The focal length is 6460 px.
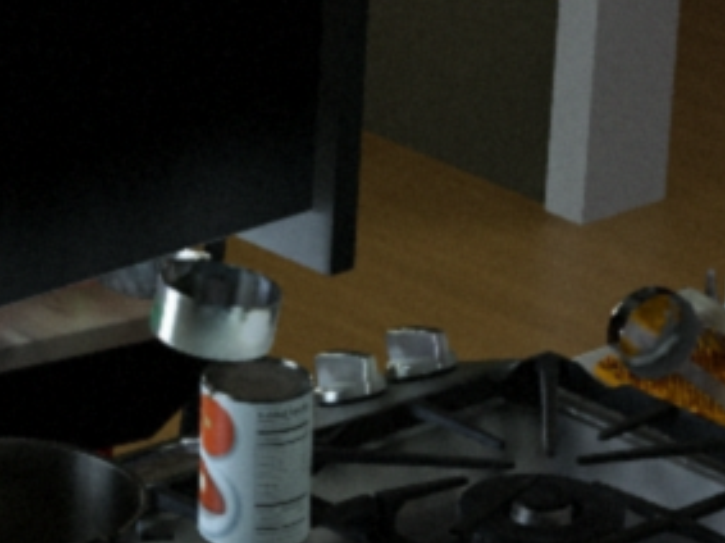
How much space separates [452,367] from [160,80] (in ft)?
4.162

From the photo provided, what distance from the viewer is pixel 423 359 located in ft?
14.979

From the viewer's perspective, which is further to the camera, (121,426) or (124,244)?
(121,426)

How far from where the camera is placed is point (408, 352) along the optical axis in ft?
15.040

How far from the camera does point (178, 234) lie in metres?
3.375

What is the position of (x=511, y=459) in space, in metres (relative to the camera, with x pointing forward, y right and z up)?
(4.546, 0.105, -0.133)

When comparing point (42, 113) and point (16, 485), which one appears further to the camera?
point (16, 485)

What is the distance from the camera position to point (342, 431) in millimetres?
4422

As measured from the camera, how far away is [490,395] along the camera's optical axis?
452.5 cm

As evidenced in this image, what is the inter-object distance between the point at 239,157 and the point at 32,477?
758 mm

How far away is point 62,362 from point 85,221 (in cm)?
147.7

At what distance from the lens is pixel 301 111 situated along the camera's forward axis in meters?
3.415

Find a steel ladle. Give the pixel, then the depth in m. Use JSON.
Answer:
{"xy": [651, 341], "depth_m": 4.636}

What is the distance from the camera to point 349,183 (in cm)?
343.5

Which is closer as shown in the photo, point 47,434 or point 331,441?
point 331,441

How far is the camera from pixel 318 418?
4.481 m

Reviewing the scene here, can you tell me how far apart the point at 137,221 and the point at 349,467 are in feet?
3.670

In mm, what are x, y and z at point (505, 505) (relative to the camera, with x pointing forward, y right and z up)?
(4323, 96, -157)
